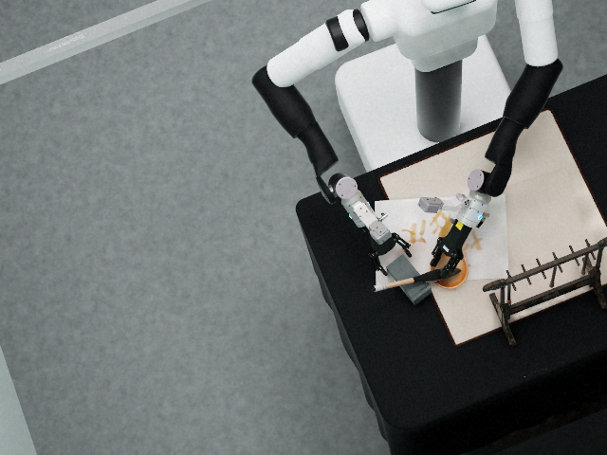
farther one between the dark brown wooden brush rack at (x=594, y=275) and the spot at pixel (x=188, y=389) - the spot at pixel (x=188, y=389)
distance from camera to the spot at pixel (x=297, y=143) - 5.41 meters
the spot at pixel (x=297, y=143) / the spot at pixel (x=120, y=43) distance - 0.69 meters
measured distance the spot at pixel (x=497, y=410) to the dark brown wooden brush rack at (x=594, y=275) - 0.49 meters
